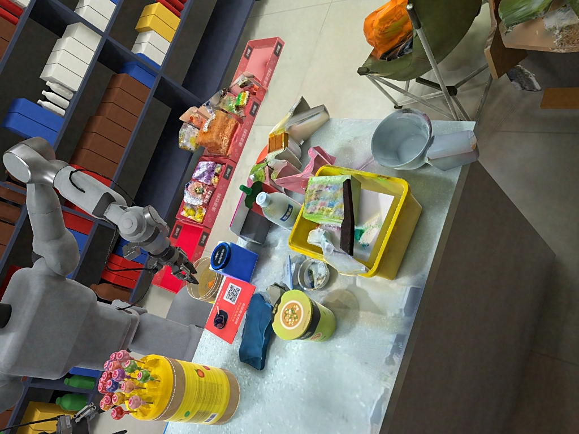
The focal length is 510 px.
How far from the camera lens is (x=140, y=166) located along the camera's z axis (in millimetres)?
3364

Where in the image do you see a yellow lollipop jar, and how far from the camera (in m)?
[195, 391], 1.130 m

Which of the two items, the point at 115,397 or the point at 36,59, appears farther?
the point at 36,59

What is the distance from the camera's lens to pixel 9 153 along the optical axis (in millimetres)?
1345

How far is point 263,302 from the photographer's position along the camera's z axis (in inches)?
50.42

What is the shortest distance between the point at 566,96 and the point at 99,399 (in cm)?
287.5

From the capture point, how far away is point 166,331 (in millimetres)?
2176

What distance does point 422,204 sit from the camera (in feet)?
3.656

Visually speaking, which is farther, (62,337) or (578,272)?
(578,272)

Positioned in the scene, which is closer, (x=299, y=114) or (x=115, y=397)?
(x=115, y=397)

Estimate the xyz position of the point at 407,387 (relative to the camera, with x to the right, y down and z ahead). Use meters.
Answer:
(0.260, 0.374, 1.130)

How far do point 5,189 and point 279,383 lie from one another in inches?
74.53

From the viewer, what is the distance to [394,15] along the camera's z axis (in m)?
1.962

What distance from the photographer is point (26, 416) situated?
2776 mm

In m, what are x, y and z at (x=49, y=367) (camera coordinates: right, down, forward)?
(-0.723, 0.452, 1.550)

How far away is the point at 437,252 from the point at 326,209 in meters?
0.246

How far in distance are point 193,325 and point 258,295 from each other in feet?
3.346

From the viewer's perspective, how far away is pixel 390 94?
248.0cm

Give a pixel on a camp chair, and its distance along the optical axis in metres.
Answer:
(403,46), 1.895 metres
